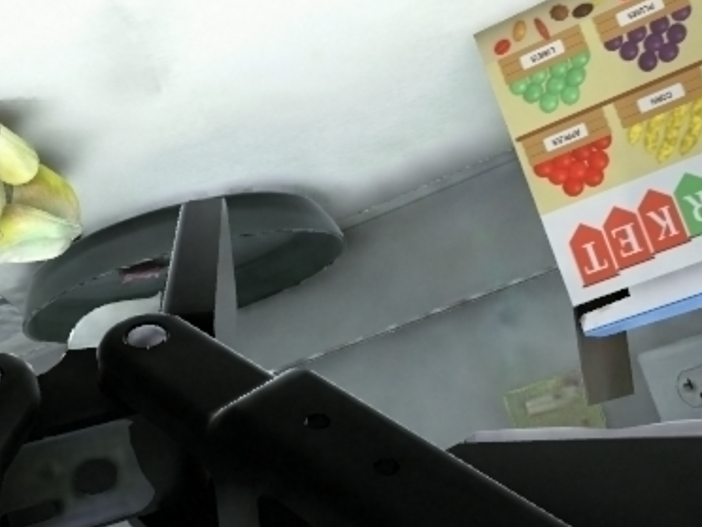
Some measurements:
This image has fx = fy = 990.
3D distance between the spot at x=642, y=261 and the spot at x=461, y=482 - 44.3 centimeters
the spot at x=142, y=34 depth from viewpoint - 43.3 centimeters
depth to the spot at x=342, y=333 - 86.0 centimeters
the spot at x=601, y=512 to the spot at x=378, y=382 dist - 76.9 centimeters
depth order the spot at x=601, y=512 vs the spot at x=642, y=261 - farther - The spot at x=642, y=261
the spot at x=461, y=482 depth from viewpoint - 8.7 centimeters
